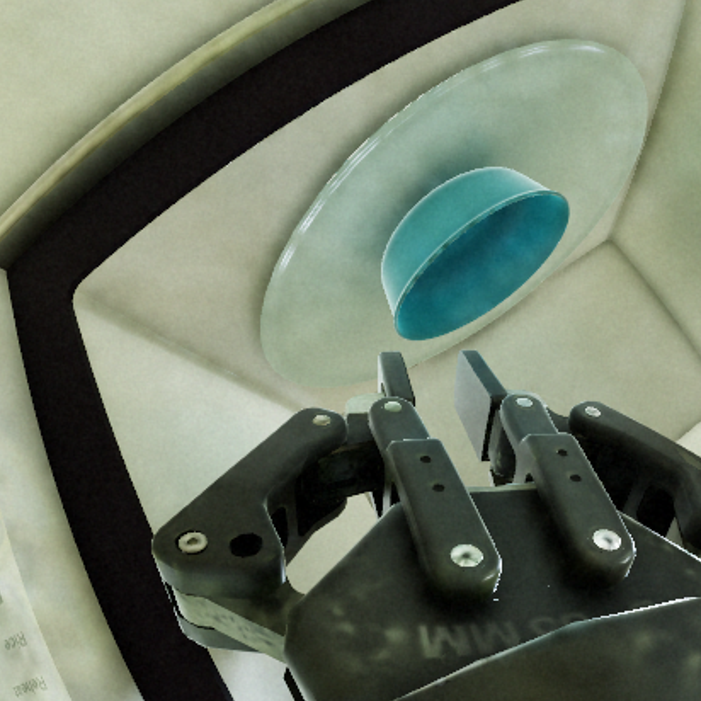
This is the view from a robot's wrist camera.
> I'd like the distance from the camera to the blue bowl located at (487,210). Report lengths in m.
About 0.205m from the camera.
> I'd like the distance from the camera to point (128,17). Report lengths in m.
About 0.153m from the camera.
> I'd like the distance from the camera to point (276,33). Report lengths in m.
About 0.175m from the camera.
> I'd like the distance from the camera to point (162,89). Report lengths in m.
About 0.174m from the camera.
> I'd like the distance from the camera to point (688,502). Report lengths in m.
About 0.089m from the camera.
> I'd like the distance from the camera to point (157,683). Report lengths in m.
About 0.121m from the camera.
